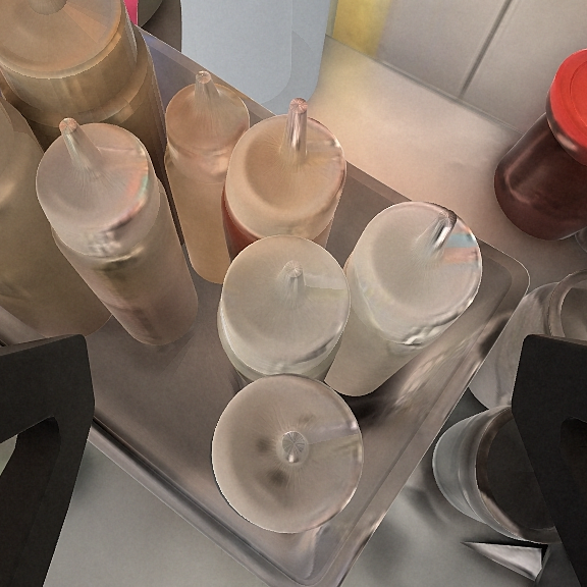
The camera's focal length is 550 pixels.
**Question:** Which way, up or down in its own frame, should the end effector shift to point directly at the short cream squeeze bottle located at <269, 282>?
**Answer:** For pointing at the short cream squeeze bottle located at <269, 282>, the required vertical shift in gripper coordinates is down.

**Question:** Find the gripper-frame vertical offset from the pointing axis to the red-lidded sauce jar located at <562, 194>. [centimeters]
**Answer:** The gripper's vertical error to the red-lidded sauce jar located at <562, 194>, expressed in its own frame, is 2.8 cm down.

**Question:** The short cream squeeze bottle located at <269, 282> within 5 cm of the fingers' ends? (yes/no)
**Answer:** No

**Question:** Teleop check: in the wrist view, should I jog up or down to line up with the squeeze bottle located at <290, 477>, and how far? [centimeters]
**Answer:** Just 6.9 cm down.

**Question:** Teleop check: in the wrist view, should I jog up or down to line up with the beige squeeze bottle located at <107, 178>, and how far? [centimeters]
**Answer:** 0.8 cm up in the tool frame.

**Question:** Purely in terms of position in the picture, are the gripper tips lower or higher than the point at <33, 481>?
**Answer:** The gripper tips are higher in the picture.

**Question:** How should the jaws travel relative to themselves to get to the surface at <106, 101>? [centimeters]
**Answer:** The fingertips need to go 7.2 cm left, 3.2 cm up and 15.7 cm forward.

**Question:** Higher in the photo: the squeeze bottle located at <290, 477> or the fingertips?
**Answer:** In the photo, the fingertips appear higher than the squeeze bottle located at <290, 477>.

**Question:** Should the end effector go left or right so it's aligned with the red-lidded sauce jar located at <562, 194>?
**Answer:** Pretty sure it's right.

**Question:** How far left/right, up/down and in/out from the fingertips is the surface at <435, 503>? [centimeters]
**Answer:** 9.0 cm right, 18.8 cm down and 16.7 cm forward, relative to the hand.

